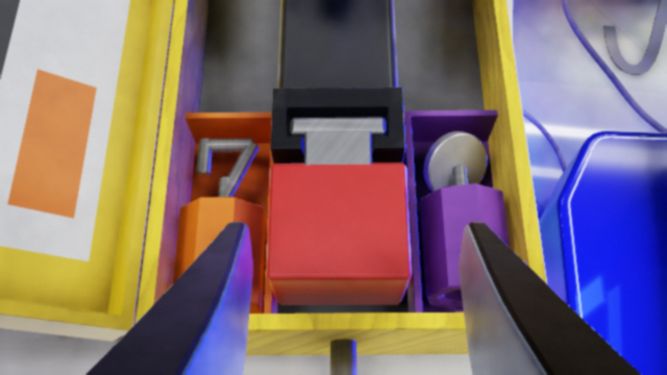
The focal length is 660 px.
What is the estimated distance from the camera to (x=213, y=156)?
0.156 meters

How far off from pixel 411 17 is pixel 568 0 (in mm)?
1061

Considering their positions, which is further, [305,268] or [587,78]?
[587,78]

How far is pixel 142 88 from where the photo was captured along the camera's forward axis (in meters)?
0.145

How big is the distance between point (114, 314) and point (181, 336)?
0.173ft

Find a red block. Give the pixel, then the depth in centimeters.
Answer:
[353, 258], 11.9 centimeters

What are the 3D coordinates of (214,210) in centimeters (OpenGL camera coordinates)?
(-2.4, -0.5, -13.2)

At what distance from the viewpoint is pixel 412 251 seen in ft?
0.436

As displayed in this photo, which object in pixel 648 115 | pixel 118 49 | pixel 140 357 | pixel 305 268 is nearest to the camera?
pixel 140 357

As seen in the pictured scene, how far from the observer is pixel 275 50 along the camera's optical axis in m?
0.168

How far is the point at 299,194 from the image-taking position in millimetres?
123

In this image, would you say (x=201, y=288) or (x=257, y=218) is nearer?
(x=201, y=288)

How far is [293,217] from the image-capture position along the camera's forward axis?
12.2 centimetres

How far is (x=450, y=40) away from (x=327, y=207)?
0.070 meters

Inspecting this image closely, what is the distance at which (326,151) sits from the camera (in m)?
0.127

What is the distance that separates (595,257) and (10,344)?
732 millimetres

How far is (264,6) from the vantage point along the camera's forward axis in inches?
6.86

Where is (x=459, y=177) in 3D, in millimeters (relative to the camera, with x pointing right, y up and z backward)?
(27, 2, -141)
